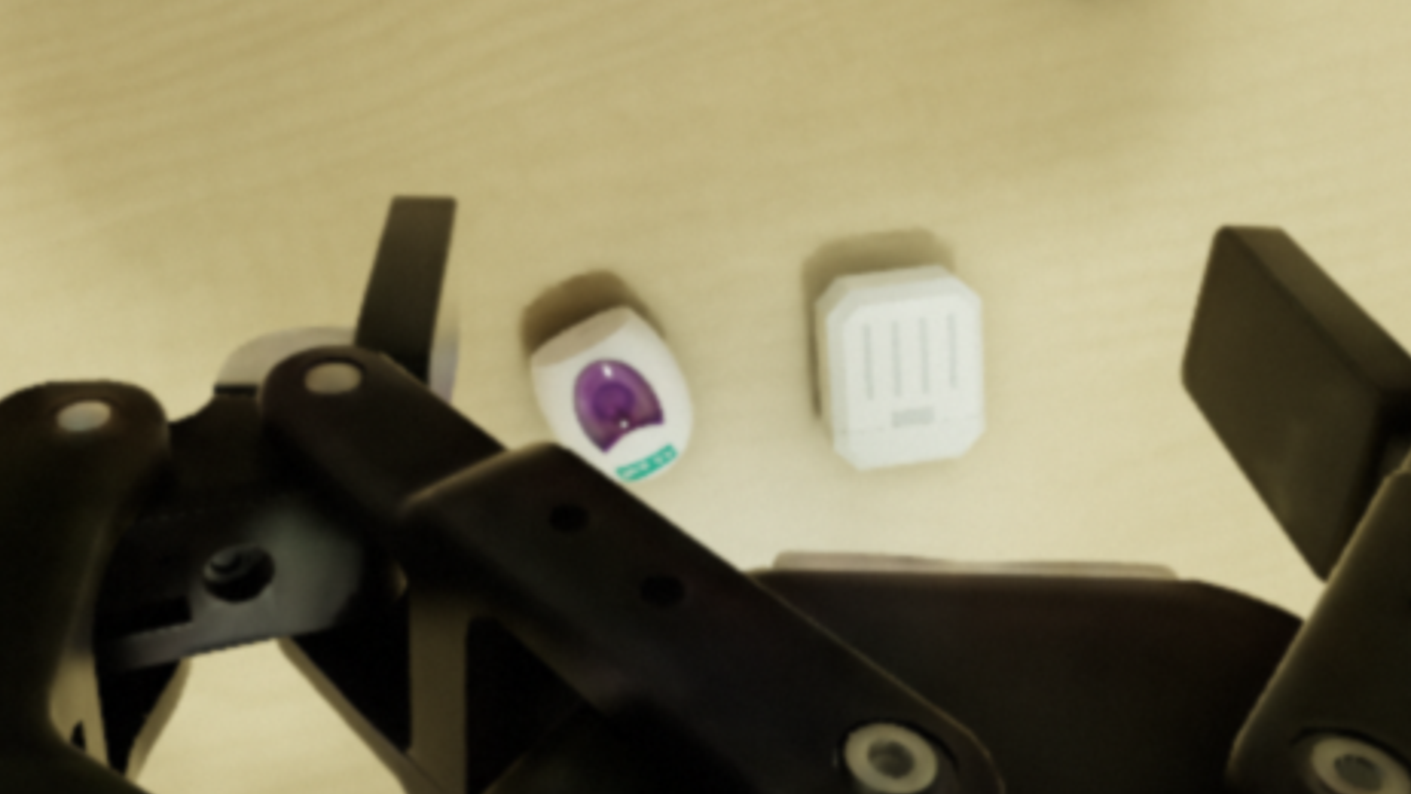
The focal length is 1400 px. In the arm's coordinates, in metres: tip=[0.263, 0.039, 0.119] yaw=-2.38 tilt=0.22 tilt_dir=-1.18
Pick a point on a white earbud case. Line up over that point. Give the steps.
White earbud case: at (893, 413)
Spot straight below the gripper: (616, 43)
Gap right in the picture ≈ 0.080 m
Gap up in the picture ≈ -0.099 m
Picture right, in the arm's axes = (cos(yaw), sin(yaw)) = (cos(-2.38), sin(-2.38)) = (-0.724, -0.690)
Picture up, in the arm's axes = (-sin(yaw), cos(yaw)) = (0.690, -0.724)
Move = gap right * picture right + gap up * picture up = 0.080 * (-0.724, -0.690) + (-0.099) * (0.690, -0.724) = (-0.126, 0.016) m
Goal = tip + move = (0.263, 0.039) + (-0.126, 0.016) = (0.137, 0.055) m
Length of the move = sqrt((-0.126)^2 + 0.016^2) = 0.127 m
Lined up already (within 0.02 m)? 0.127 >= 0.02, so no
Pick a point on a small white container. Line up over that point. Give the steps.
Small white container: at (648, 422)
Spot straight below the gripper: (616, 43)
Gap right in the picture ≈ 0.011 m
Gap up in the picture ≈ -0.102 m
Picture right, in the arm's axes = (cos(yaw), sin(yaw)) = (cos(-2.38), sin(-2.38)) = (-0.724, -0.690)
Picture up, in the arm's axes = (-sin(yaw), cos(yaw)) = (0.690, -0.724)
Move = gap right * picture right + gap up * picture up = 0.011 * (-0.724, -0.690) + (-0.102) * (0.690, -0.724) = (-0.078, 0.066) m
Goal = tip + move = (0.263, 0.039) + (-0.078, 0.066) = (0.185, 0.105) m
Length of the move = sqrt((-0.078)^2 + 0.066^2) = 0.102 m
Lined up already (within 0.02 m)? 0.102 >= 0.02, so no
